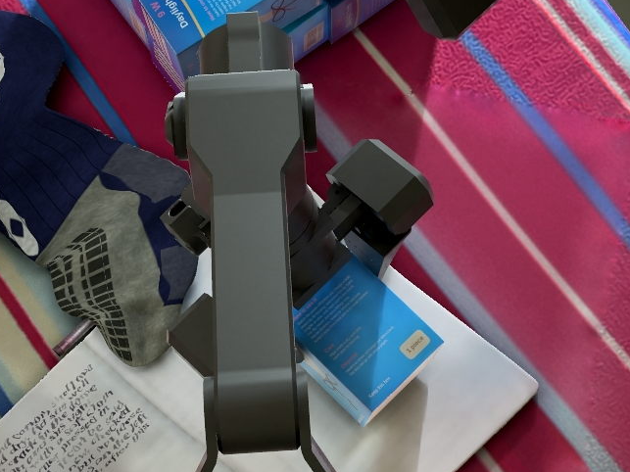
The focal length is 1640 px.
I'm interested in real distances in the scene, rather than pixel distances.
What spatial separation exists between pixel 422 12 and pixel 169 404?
0.398 m

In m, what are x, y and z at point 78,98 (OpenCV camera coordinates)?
(-0.172, -0.100, 1.196)

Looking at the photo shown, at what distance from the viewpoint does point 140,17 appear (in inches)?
44.11

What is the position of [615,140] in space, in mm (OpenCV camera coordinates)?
(217, -69, 1183)

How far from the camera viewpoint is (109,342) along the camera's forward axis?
3.721 ft

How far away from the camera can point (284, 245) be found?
816mm

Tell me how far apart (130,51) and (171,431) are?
0.283m

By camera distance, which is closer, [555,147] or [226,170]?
[226,170]

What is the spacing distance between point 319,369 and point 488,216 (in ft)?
0.582

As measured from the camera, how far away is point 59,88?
47.15 inches

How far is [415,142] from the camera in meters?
1.184

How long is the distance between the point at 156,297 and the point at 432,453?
21.9 cm

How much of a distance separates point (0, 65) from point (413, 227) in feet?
1.056

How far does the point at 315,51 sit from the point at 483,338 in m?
0.244

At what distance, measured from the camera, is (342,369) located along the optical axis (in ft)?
3.493

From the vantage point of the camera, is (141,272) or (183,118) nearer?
(183,118)

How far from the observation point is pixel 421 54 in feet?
3.940

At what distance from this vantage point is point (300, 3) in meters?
1.112

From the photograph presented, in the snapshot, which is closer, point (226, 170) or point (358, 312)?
point (226, 170)

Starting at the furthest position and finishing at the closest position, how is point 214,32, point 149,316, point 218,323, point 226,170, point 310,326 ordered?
point 149,316 > point 310,326 > point 214,32 > point 226,170 > point 218,323

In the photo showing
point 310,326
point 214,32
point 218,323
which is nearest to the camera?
point 218,323

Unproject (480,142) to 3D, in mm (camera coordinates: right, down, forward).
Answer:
(119, -67, 1184)

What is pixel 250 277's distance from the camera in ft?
2.636
